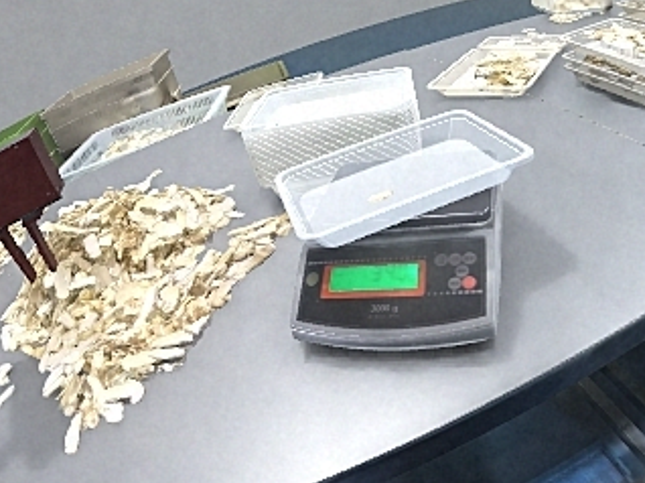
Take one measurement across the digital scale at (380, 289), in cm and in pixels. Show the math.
Actual size ≈ 19.1 cm
Opposite edges: (298, 266), (500, 266)
Size in the image = 500 − 298 = 202 px
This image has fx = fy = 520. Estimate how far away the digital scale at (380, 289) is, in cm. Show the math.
Depth = focal length × actual size / size in the image = 520 × 19.1 / 202 = 49.2 cm
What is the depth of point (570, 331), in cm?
43.0
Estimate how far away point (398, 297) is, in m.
0.451
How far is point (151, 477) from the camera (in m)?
0.401
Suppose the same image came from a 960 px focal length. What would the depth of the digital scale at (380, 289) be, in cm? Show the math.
Depth = focal length × actual size / size in the image = 960 × 19.1 / 202 = 90.8 cm
